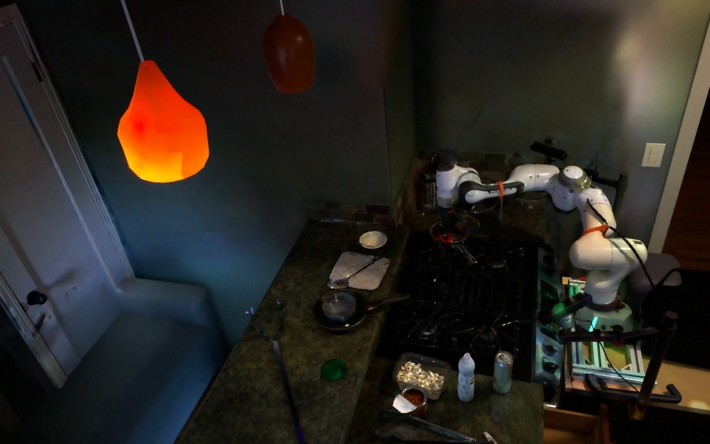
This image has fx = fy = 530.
Which is the far one, the silver drink can at column 500, row 363 or the grate at column 485, row 243?
A: the silver drink can
B: the grate
B
How far would I have to move to get from the quilted fabric mat at column 349, row 260 to the silver drink can at column 500, row 363 in a straight line?
A: 2.4 feet
B: 0.9 feet
C: 0.6 feet
D: 1.5 feet
A
the spot at column 345, row 58 or the spot at column 121, row 160 nearer to camera
A: the spot at column 345, row 58
B: the spot at column 121, row 160
A
From the camera's point of view, is the quilted fabric mat at column 349, row 260 or the spot at column 229, row 226 farther away?
A: the spot at column 229, row 226
B: the quilted fabric mat at column 349, row 260
A
what is distance of the spot at column 84, row 141 to the camera
A: 4.2 feet
B: 17.1 feet
C: 34.5 feet
D: 8.5 feet
D
Estimate the distance from the camera to the spot at column 627, row 220.
A: 8.5 feet
B: 4.3 feet
A
I need the actual distance from the grate at column 485, row 243 to the spot at column 156, row 18, not the on-screen one.
A: 1.4 feet
B: 2.8 feet
C: 10.9 feet
D: 5.5 feet
D
